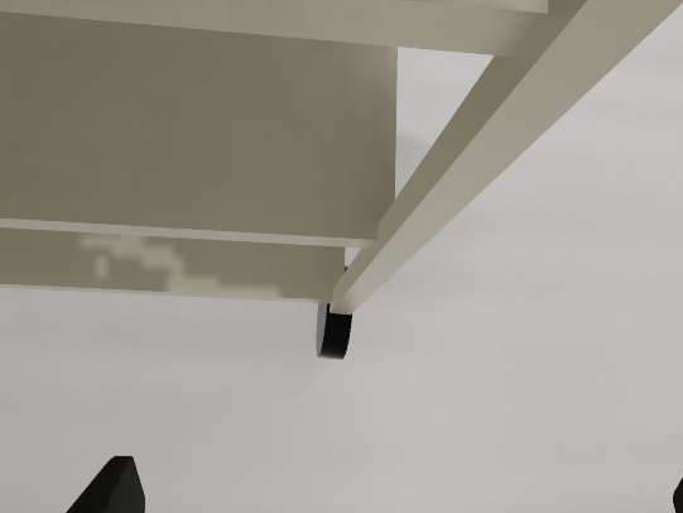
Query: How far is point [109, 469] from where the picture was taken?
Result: 96 mm.
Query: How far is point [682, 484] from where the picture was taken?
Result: 105 mm.
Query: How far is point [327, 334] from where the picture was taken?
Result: 730 mm.
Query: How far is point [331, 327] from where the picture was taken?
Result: 728 mm.
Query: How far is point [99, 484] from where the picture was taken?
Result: 92 mm.
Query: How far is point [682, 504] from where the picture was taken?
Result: 105 mm.
